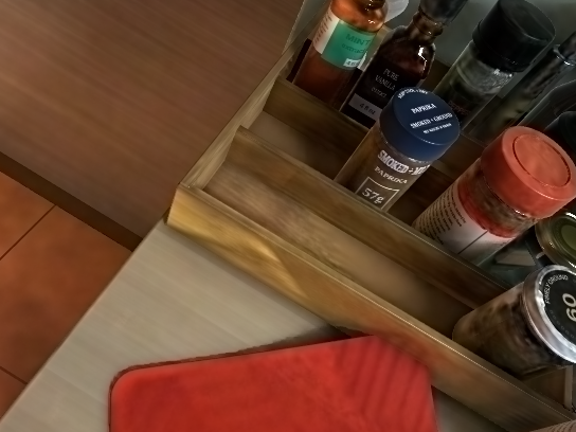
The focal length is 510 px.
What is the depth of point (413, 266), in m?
0.365
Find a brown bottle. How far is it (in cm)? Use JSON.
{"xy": [337, 59], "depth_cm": 37.4}
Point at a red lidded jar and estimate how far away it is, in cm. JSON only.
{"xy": [459, 218], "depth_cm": 33.5}
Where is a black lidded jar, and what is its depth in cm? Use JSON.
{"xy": [475, 73], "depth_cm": 39.9}
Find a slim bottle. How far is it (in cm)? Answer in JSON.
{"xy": [492, 124], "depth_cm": 42.5}
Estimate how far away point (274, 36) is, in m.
1.969
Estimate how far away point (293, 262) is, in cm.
30.4
